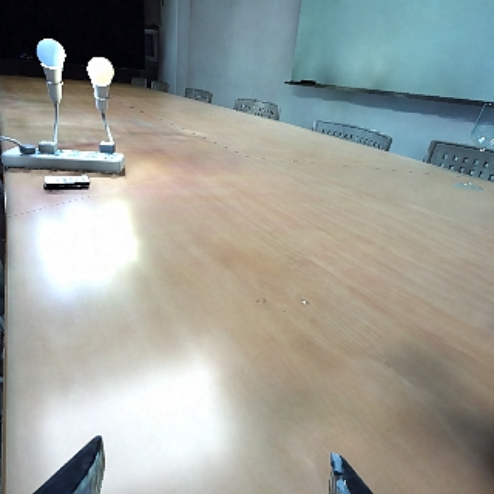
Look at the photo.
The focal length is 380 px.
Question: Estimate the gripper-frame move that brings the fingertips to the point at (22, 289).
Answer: 24.4 centimeters to the left; 10.0 centimeters down; 32.2 centimeters forward

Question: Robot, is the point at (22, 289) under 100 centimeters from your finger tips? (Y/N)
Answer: Y

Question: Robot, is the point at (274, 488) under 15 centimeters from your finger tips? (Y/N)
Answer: N

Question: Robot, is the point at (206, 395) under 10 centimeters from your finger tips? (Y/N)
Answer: N

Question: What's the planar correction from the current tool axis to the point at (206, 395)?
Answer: 2.1 centimeters to the left; 13.3 centimeters down

